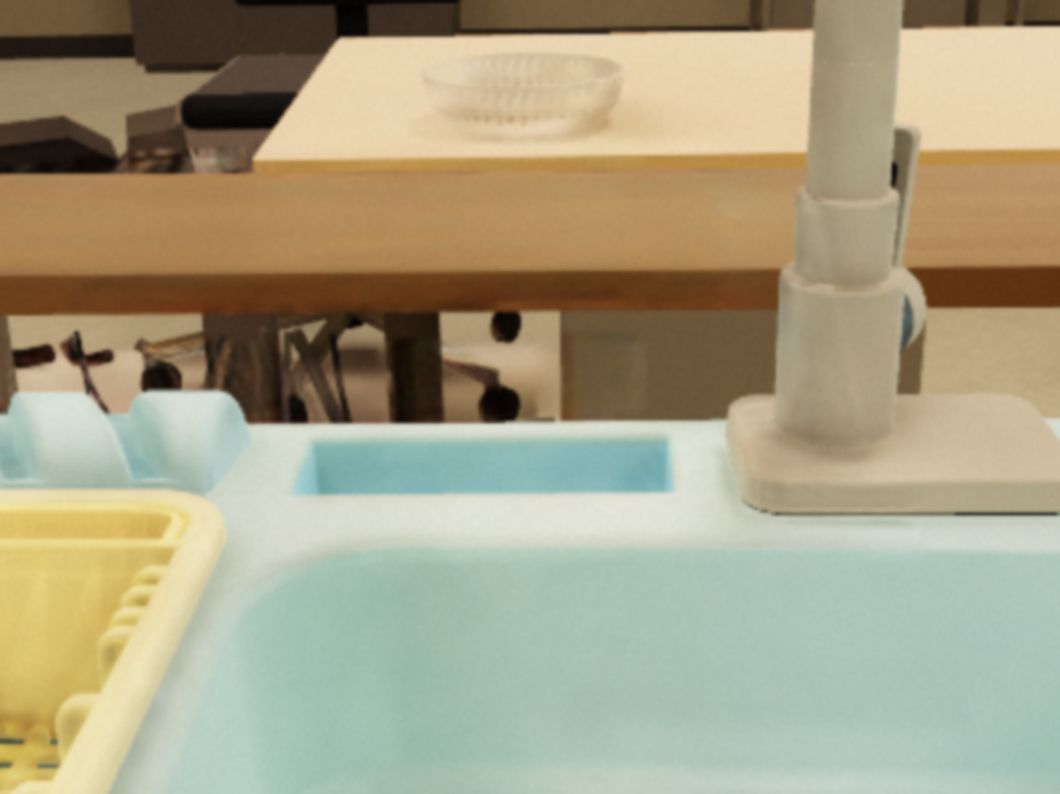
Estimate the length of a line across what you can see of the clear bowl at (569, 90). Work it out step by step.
True size ≈ 16.2 cm
Edge pixels: (426, 94), (620, 94)
Size in the image = 620 - 426 = 194 px
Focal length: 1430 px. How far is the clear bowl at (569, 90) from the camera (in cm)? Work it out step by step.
Depth = focal length · true size / size in the image = 1430 · 16.2 / 194 = 119.4 cm
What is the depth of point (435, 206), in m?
0.537
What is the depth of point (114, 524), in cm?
31.8
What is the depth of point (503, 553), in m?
0.315
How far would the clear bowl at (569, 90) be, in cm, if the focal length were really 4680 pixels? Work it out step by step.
Depth = focal length · true size / size in the image = 4680 · 16.2 / 194 = 390.8 cm
